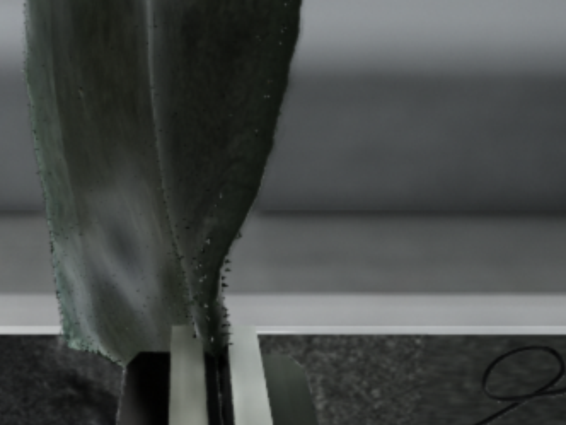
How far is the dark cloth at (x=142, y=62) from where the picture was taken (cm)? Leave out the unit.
16.4

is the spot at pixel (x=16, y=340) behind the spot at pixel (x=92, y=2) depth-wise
Yes.

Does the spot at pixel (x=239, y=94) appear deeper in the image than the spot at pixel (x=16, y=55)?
No.

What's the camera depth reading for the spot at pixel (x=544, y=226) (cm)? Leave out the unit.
48.1

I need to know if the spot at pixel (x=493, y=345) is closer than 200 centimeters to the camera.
Yes.

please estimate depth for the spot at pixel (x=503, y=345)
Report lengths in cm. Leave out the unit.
136.0

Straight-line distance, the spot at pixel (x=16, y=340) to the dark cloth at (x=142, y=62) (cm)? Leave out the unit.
119.4

